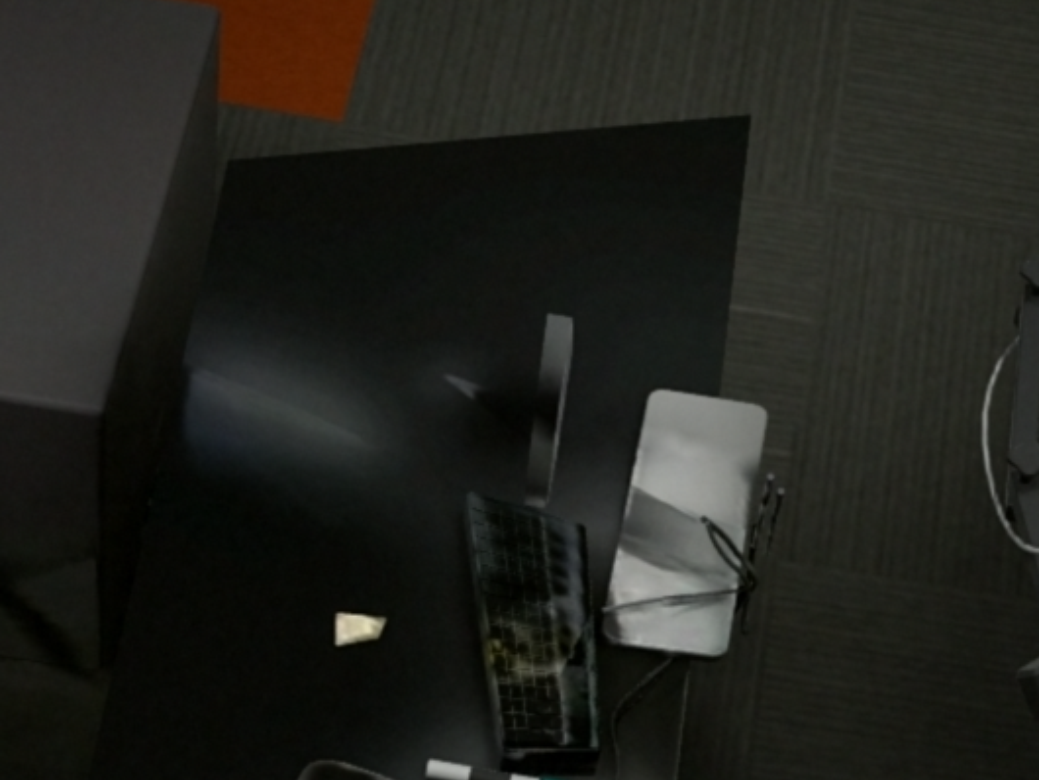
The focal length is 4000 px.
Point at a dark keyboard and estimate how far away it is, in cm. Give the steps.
Location: (522, 649)
Opposite edges: (480, 637), (593, 629)
Size in the image = sqrt((593 - 480)**2 + (637 - 629)**2) = 113 px
Real size ~ 9.6 cm
Depth = focal length * real size / size in the image = 4000 * 9.6 / 113 = 339.8 cm
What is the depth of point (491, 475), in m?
3.56
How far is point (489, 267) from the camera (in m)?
3.73
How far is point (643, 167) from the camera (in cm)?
385.5
